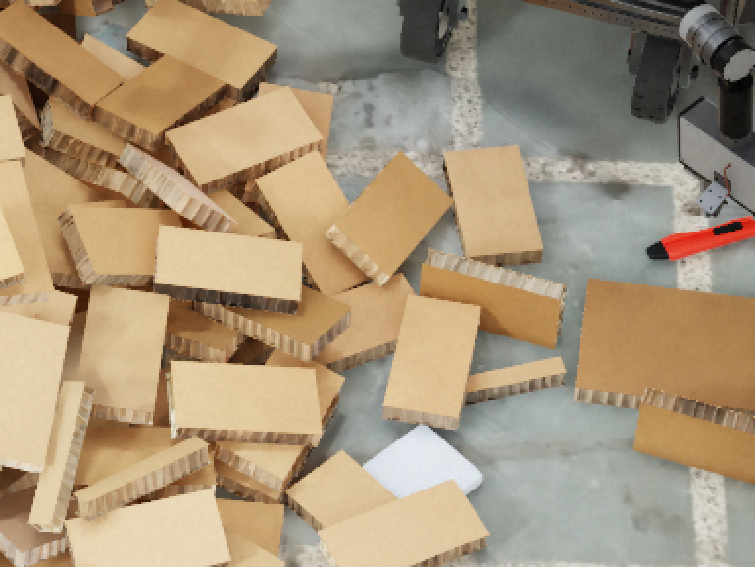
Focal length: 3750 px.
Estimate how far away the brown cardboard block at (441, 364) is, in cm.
461.5
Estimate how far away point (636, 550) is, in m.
4.51
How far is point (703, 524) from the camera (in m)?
4.53
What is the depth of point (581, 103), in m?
4.97
